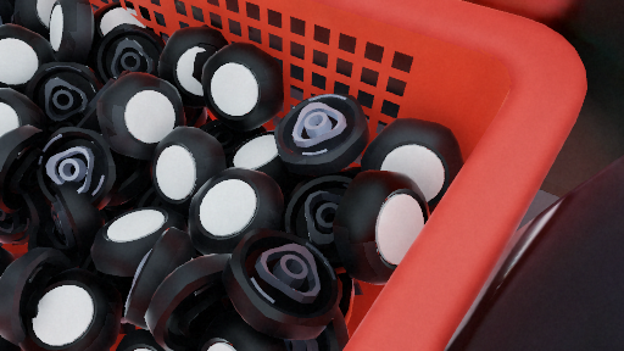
Judging by depth only, is the red plastic basket at <521, 99> nearer to the viewer than point <596, 234>? Return a boolean.
Answer: false
Which object, the black dial at <276, 306> or point <166, 216>, has more distance to the camera?
Answer: point <166, 216>
Please report the distance between the lens and point <265, 184>.
Answer: 0.153 meters
Depth estimate for point <546, 156>, please.
Answer: 0.105 meters
